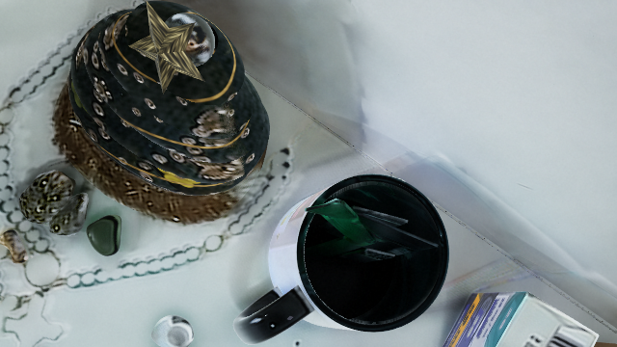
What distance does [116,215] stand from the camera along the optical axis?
24.77 inches

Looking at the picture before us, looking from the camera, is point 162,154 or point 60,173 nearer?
point 162,154

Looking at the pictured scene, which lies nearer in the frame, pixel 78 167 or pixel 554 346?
pixel 554 346

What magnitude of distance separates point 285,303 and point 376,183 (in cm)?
7.9

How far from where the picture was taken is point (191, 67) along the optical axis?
433 millimetres

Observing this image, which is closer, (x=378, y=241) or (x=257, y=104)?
(x=257, y=104)

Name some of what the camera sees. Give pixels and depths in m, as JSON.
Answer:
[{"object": "green stone", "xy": [102, 237], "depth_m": 0.622}, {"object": "green strip", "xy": [359, 230], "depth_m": 0.582}, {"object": "speckled grey stone", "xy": [59, 192], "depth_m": 0.616}, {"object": "small brown stone", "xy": [21, 253], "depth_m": 0.618}, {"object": "dark small ornamental tree", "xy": [166, 73], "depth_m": 0.441}]

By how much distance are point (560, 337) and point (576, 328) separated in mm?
10

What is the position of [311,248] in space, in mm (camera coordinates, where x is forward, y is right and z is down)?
(633, 2, 44)

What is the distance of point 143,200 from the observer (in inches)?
25.00

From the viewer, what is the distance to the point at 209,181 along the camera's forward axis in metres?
0.592

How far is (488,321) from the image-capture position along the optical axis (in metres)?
0.610

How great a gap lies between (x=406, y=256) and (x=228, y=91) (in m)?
0.194

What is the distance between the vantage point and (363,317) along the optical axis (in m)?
0.632

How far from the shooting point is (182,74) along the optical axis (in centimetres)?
47.4

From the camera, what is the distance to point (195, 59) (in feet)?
1.444

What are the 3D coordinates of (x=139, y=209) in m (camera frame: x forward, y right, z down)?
(0.638, -0.100, 0.021)

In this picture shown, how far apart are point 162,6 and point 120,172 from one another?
0.175 m
